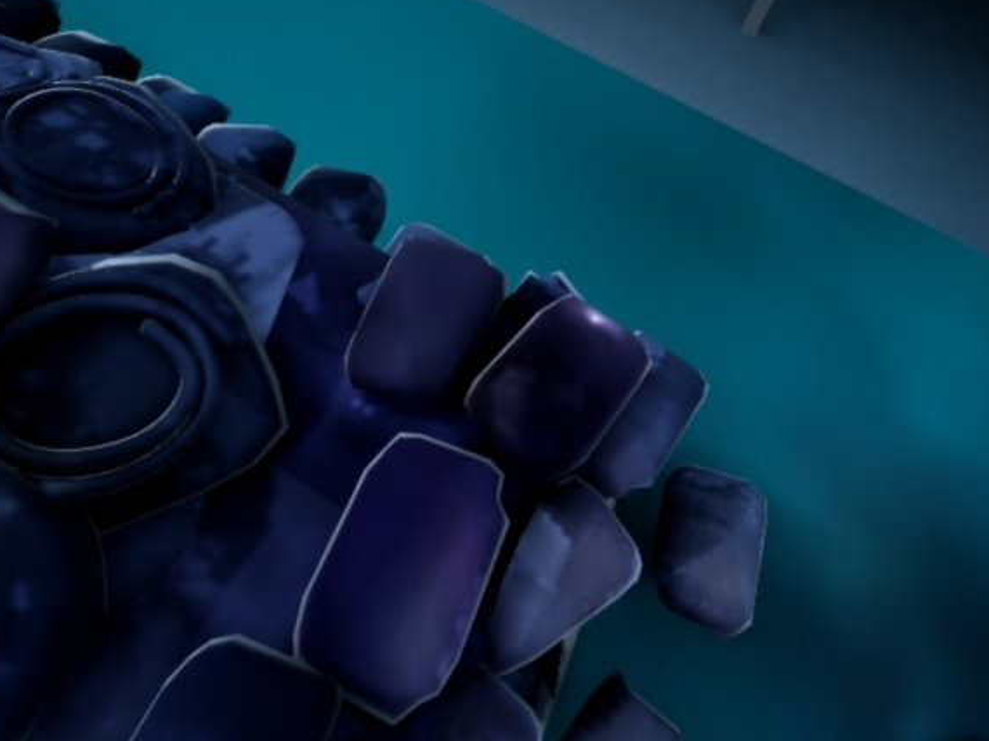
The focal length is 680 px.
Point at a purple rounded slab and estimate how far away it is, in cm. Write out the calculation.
Location: (366, 583)
Endpoints: (331, 539), (477, 609)
Apparent size = √((477 − 331)² + (609 − 539)²) = 162 px
Actual size ≈ 5.2 cm
Distance from the camera = focal length × actual size / apparent size = 680 × 5.2 / 162 = 21.8 cm
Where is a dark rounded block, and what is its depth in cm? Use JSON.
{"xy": [556, 413], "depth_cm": 24.3}
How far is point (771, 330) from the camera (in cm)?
46.1
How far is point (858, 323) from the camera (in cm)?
47.3
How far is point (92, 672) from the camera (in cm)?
21.1
